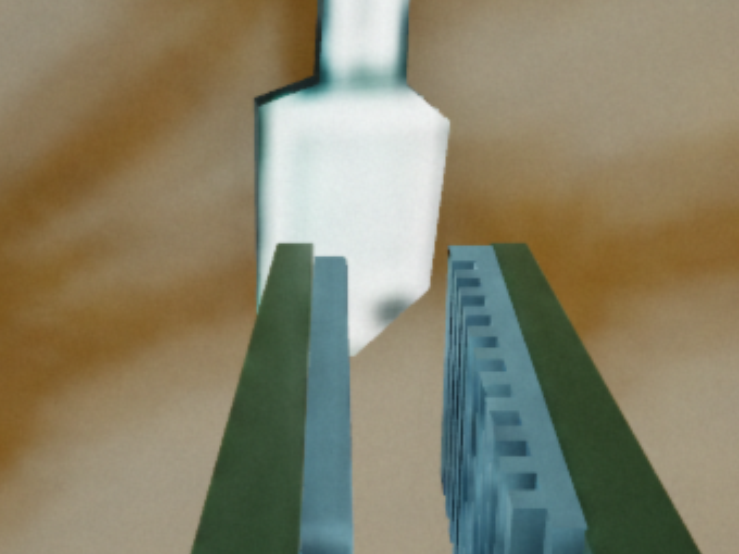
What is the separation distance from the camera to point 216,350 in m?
0.223

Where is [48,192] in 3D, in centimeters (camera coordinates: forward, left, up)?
(20.9, 5.5, 1.5)

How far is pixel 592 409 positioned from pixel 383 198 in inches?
3.14

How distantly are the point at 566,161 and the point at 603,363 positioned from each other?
0.040 metres

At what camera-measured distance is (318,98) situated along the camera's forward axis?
0.491ft

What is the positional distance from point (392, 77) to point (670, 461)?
11.7 cm

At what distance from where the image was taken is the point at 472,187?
0.211 metres

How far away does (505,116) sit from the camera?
206 millimetres

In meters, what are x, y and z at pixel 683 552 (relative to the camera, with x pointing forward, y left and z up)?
(0.067, -0.017, -0.015)

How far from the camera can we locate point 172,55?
20.0cm

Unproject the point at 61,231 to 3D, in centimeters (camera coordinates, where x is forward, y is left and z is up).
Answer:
(21.3, 5.4, 0.8)

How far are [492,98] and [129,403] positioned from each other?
8.7 cm

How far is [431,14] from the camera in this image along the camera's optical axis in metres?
0.199

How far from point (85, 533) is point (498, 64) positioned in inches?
4.76

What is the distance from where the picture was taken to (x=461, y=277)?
0.105 m

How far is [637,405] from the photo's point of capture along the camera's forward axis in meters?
0.230

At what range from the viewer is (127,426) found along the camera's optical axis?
229 mm
